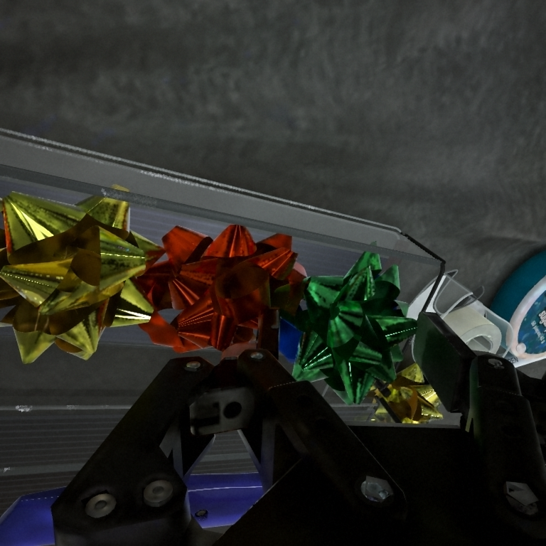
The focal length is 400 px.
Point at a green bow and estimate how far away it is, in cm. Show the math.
Location: (337, 350)
Edge pixels: (329, 275), (369, 390)
Span in the image = sqrt((369 - 329)^2 + (390 - 275)^2) = 122 px
True span: about 5.1 cm
Depth = focal length * true span / span in the image = 400 * 5.1 / 122 = 16.7 cm
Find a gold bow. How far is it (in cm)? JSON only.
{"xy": [75, 263], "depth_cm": 14.3}
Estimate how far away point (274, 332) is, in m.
0.143
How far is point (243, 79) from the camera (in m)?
0.147
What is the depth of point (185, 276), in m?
0.140
